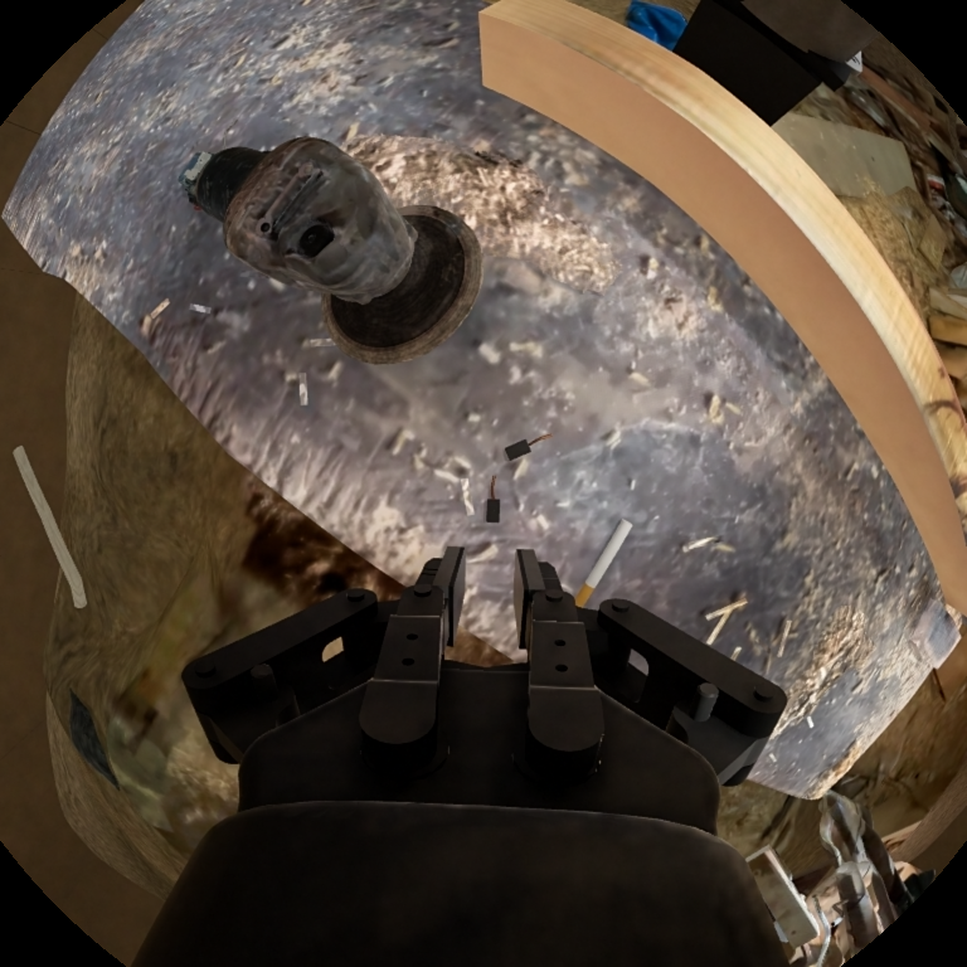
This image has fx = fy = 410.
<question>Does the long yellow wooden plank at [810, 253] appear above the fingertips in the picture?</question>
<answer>Yes.</answer>
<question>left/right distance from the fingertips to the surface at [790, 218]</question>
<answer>Right by 15.3cm.</answer>
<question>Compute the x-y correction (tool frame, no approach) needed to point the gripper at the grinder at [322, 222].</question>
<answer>Left by 7.3cm and up by 14.7cm.</answer>
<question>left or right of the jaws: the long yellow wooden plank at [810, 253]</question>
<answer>Right.</answer>
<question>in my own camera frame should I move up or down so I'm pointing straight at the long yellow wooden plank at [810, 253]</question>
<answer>Up.</answer>
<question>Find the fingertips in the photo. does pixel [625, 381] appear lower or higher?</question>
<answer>Higher.</answer>
